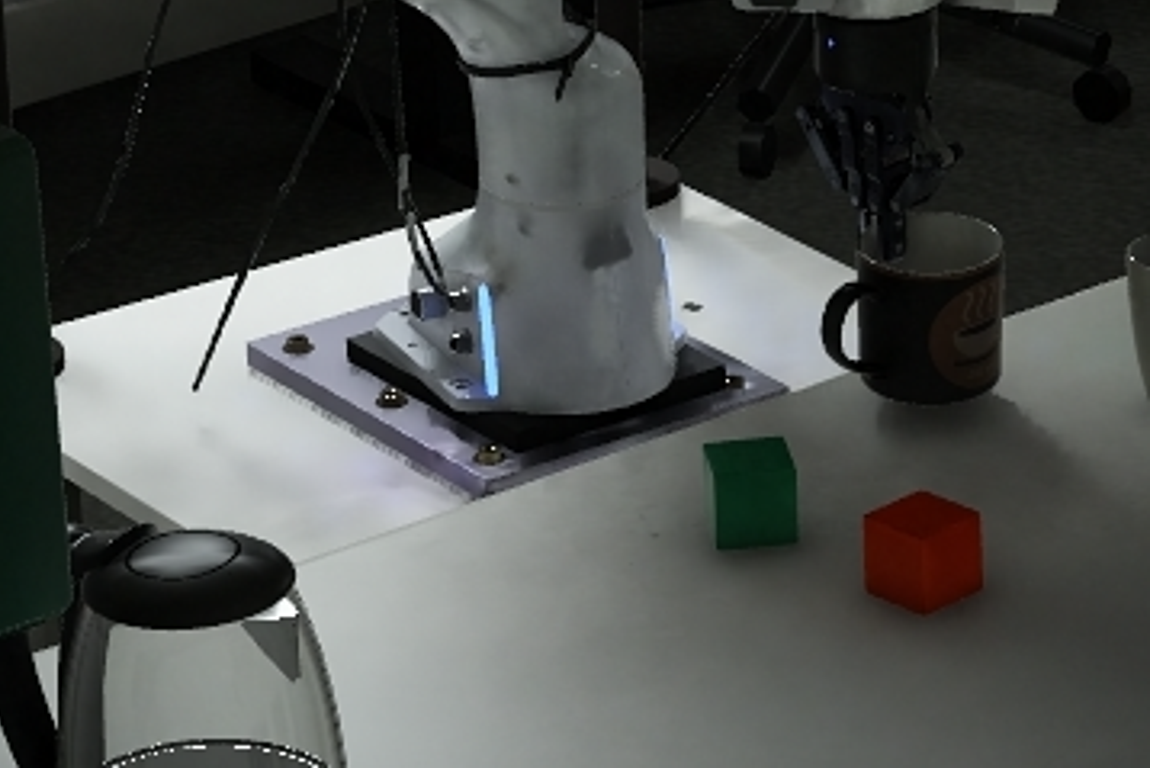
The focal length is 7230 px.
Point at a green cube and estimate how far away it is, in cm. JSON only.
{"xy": [740, 512], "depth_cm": 428.3}
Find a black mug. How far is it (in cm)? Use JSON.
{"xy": [920, 345], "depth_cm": 441.0}
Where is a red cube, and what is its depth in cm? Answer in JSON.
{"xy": [907, 547], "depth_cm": 418.5}
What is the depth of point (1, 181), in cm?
348.1
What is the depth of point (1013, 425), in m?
4.431
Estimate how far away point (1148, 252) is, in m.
4.433
